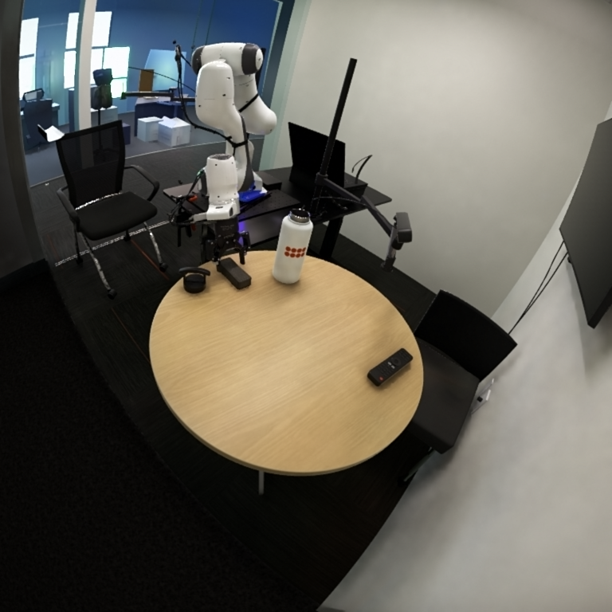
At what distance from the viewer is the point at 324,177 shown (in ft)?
3.984

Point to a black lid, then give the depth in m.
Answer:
(190,286), 0.849 m

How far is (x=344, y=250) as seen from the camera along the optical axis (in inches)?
102.22

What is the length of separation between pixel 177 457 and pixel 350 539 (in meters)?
0.787

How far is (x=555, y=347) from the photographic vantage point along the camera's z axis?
2.400 feet

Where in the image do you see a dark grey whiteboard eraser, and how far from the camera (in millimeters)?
[235,277], 910 millimeters

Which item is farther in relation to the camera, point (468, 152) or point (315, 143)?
point (468, 152)

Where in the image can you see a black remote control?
[397,364]

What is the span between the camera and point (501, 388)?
39.72 inches

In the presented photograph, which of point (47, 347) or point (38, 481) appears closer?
point (38, 481)

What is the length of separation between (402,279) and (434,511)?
1.960 m

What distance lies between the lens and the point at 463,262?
217.5cm

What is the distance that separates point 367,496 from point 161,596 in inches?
37.32

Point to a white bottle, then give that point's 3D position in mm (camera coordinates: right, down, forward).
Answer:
(295,244), at (-31, -178, 885)

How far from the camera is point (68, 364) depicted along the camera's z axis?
4.102 feet

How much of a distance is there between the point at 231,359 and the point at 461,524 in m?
0.713

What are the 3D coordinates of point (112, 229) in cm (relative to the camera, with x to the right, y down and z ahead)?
(-107.1, -42.2, 146.1)

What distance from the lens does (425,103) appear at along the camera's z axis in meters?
1.798

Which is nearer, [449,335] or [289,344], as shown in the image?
[289,344]

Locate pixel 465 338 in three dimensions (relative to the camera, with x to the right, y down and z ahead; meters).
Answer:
(0.690, 0.139, 1.219)

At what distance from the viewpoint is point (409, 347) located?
89.6 centimetres
